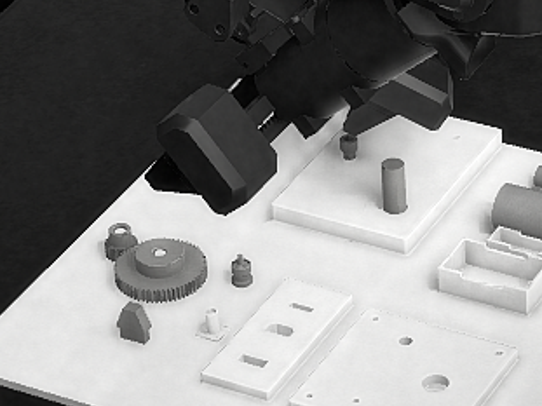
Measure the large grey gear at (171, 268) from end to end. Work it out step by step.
Real span ≈ 6.2 cm
Opposite edges: (115, 276), (207, 264)
Apparent span = √((207 - 115)² + (276 - 264)²) = 93 px
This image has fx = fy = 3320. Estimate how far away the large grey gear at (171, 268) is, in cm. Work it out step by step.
Distance from the camera = focal length · real span / apparent span = 3320 · 6.2 / 93 = 221.3 cm
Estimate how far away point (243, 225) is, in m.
2.29
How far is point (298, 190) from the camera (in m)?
2.30
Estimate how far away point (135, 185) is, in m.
2.34
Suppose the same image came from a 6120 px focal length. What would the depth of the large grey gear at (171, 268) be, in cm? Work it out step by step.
Distance from the camera = focal length · real span / apparent span = 6120 · 6.2 / 93 = 408.0 cm
